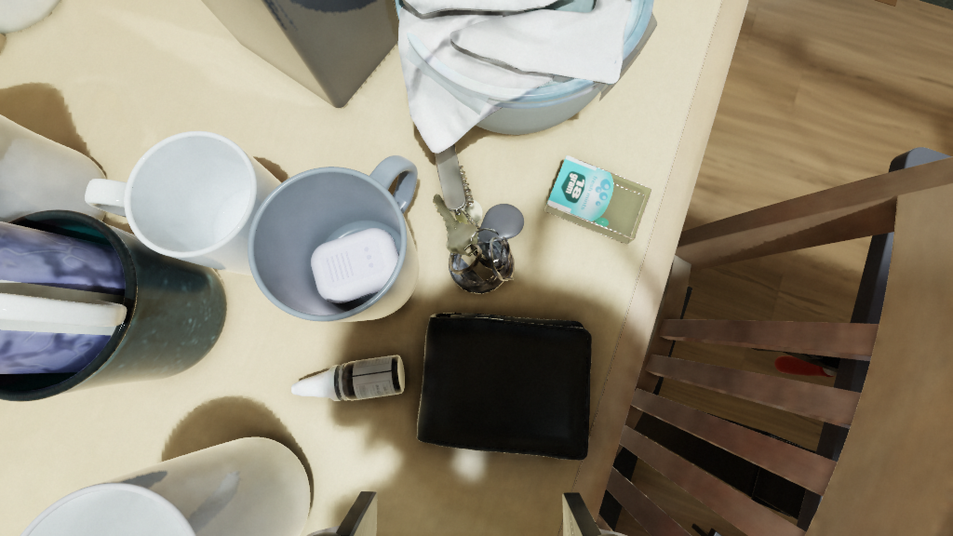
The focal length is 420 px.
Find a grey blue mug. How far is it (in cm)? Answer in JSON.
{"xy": [353, 201], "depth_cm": 27.9}
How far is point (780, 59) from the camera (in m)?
1.20
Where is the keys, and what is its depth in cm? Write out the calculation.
Position in the image: (464, 234)
Opposite edges: (445, 224), (517, 207)
Apparent span = √((517 - 445)² + (224 - 207)²) = 74 px
Physical span ≈ 5.7 cm
Depth = focal length × physical span / apparent span = 420 × 5.7 / 74 = 32.4 cm
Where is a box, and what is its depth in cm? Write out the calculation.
Position in the image: (588, 192)
Opposite edges: (554, 182), (642, 217)
Apparent span = √((642 - 554)² + (217 - 182)²) = 95 px
Physical span ≈ 6.9 cm
Depth = focal length × physical span / apparent span = 420 × 6.9 / 95 = 30.5 cm
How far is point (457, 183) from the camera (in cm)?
31.6
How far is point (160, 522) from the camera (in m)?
0.25
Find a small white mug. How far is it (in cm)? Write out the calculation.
Position in the image: (175, 189)
Opposite edges: (162, 253), (201, 131)
Apparent span = √((201 - 162)² + (253 - 131)²) = 128 px
Physical span ≈ 7.6 cm
Depth = focal length × physical span / apparent span = 420 × 7.6 / 128 = 24.9 cm
